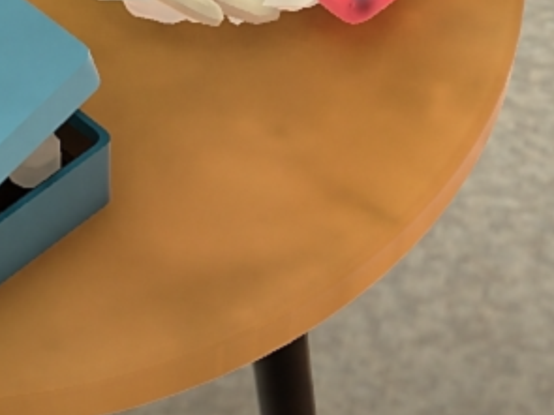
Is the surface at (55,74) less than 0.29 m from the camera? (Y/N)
N
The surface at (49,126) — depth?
0.423 m
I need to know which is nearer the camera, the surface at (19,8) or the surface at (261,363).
the surface at (19,8)
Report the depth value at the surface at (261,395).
0.714 m
